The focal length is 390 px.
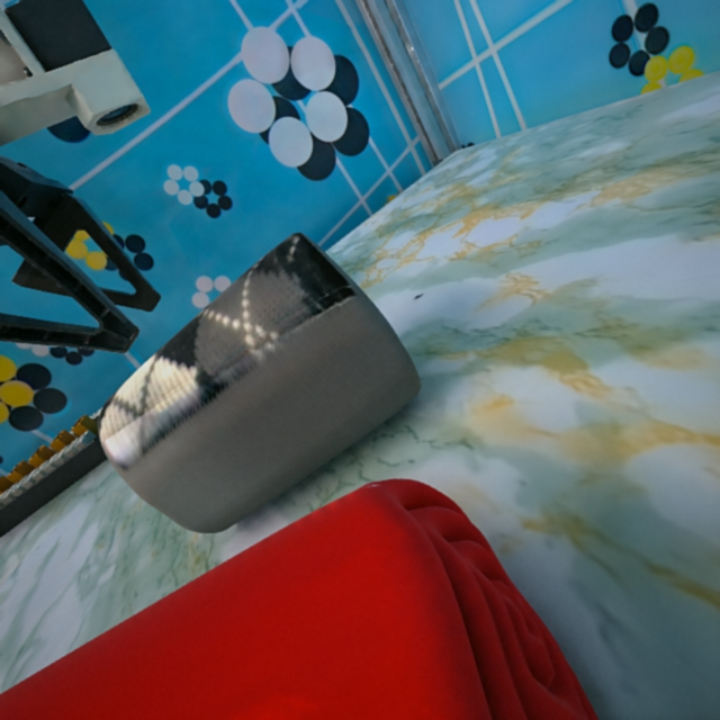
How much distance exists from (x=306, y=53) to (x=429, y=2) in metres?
0.12

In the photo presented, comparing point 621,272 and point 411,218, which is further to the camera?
point 411,218

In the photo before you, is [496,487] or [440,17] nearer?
[496,487]

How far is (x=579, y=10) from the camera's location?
267 millimetres

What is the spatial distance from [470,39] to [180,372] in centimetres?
41.0

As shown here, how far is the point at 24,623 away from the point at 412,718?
0.22 meters

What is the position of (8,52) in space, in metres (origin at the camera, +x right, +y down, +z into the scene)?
(-0.152, -0.133, 0.169)

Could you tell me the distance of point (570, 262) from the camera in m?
0.14

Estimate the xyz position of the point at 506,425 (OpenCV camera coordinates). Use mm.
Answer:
(38, 17, 101)

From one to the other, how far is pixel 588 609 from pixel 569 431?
1.47 inches

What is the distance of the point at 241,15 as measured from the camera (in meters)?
0.37

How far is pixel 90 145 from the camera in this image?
355 millimetres

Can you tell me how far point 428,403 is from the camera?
0.12 metres

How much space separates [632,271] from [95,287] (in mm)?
203

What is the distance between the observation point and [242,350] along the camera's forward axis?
96 mm

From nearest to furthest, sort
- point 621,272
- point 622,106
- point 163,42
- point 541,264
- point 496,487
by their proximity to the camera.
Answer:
point 496,487, point 621,272, point 541,264, point 622,106, point 163,42

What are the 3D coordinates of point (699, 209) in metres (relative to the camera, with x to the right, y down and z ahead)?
(0.107, -0.047, 0.123)

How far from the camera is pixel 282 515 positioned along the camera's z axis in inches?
4.83

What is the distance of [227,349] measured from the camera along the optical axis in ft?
0.32

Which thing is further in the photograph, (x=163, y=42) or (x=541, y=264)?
(x=163, y=42)

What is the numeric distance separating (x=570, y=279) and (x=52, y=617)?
0.23m

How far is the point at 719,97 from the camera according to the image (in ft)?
0.56

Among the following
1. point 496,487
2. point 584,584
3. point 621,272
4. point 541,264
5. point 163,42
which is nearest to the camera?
point 584,584
